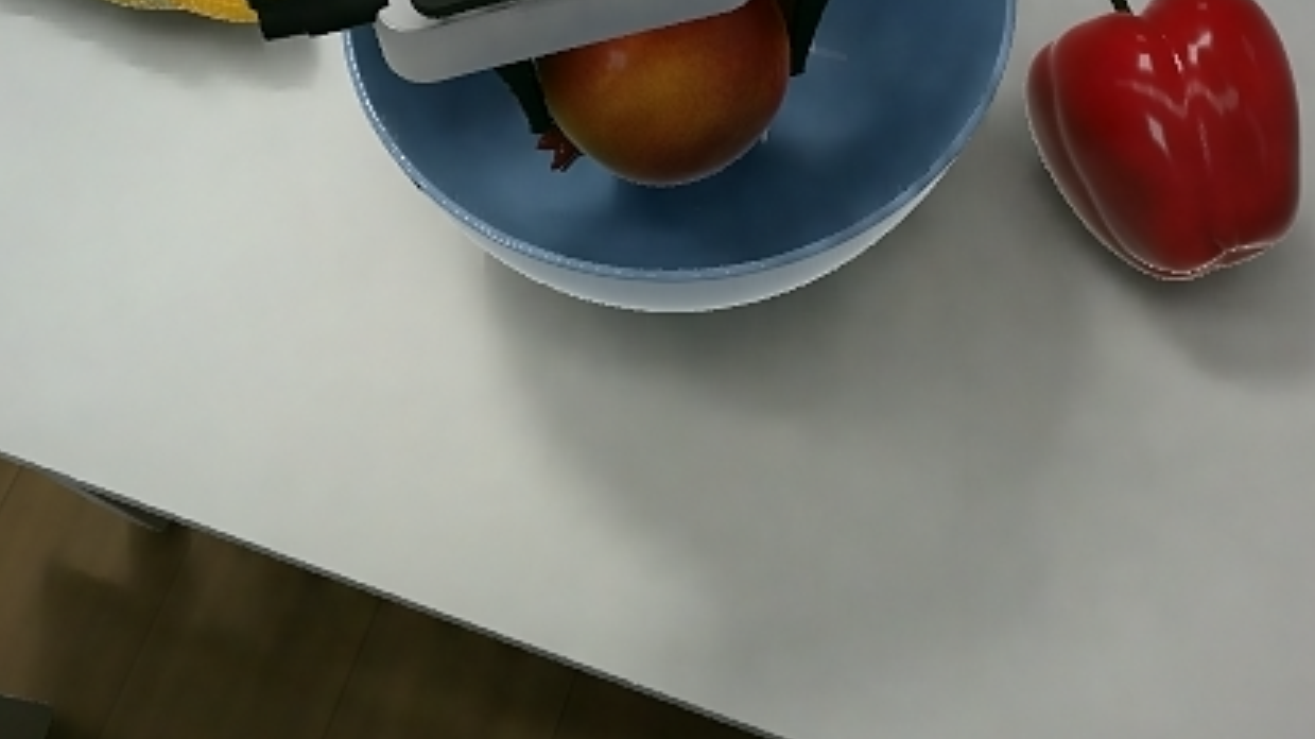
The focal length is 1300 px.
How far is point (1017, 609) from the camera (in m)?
0.401
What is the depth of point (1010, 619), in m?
0.400
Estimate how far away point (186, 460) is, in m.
0.436
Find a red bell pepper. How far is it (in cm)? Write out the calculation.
Location: (1147, 119)
Edge pixels: (1032, 130), (1301, 130)
Span in the image = 1301 − 1032 = 269 px
Physical span ≈ 8.0 cm
Distance = focal length × physical span / span in the image = 1300 × 8.0 / 269 = 38.7 cm
